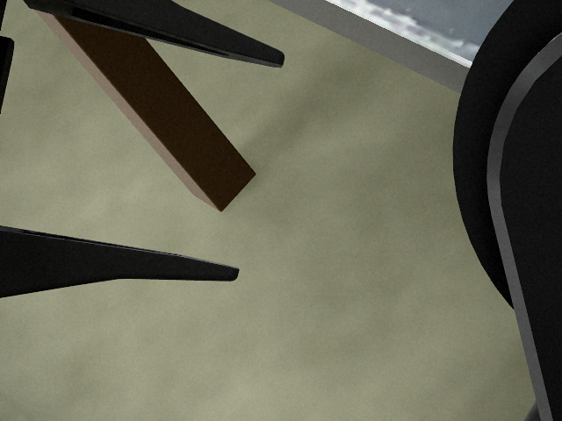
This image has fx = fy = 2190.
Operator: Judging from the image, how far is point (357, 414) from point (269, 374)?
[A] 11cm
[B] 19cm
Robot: A
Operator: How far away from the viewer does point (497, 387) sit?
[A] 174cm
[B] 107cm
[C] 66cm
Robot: A
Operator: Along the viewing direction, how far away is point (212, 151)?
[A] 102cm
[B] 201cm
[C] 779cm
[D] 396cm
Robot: B
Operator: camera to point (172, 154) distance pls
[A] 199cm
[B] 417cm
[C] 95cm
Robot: A
